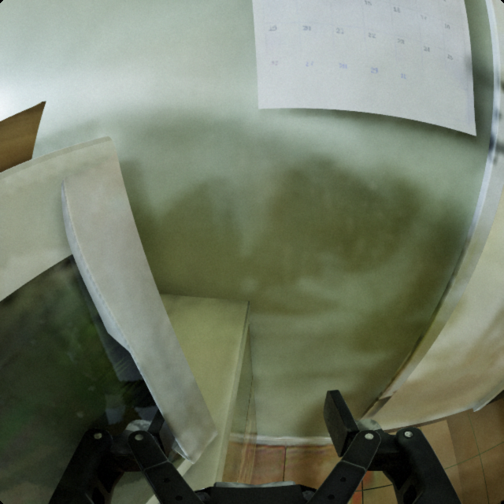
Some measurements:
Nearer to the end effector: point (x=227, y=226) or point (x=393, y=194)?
It would be point (x=227, y=226).
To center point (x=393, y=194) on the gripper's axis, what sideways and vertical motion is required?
You'd move 20.0 cm right and 15.3 cm up.
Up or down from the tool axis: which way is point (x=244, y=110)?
Move the gripper up.
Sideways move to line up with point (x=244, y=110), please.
Maybe 1.1 cm left.
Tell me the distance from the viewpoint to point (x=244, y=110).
Roughly 27.0 cm from the viewpoint.
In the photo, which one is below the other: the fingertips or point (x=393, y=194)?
In the photo, the fingertips are below point (x=393, y=194).
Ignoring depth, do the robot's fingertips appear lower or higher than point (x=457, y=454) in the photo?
The robot's fingertips are higher in the photo.
